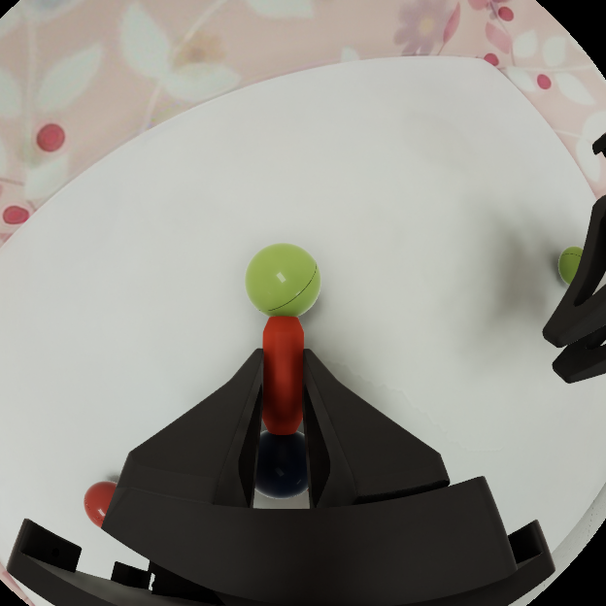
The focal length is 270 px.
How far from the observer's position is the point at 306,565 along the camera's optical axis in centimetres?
2.7

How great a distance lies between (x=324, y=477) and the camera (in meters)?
0.08

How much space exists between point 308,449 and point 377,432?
4.7 centimetres

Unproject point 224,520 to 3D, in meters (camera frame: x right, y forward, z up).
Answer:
(-0.011, 0.031, -0.033)

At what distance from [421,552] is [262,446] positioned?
0.09 metres

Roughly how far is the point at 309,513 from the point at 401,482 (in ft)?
0.05

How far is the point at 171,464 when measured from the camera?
0.04 m

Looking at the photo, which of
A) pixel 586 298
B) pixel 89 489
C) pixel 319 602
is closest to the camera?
pixel 319 602

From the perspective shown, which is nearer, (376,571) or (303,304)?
(376,571)

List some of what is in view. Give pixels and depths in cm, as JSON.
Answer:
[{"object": "green ball", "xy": [275, 280], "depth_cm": 10.5}]

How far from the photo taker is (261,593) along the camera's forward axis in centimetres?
2.3

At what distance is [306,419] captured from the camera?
96 mm

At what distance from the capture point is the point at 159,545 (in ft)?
0.09

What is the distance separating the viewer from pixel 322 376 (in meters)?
0.08

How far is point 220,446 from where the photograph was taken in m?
0.05

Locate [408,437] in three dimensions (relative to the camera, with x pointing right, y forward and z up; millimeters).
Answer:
(23, 50, -28)

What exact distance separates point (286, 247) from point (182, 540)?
0.10 meters
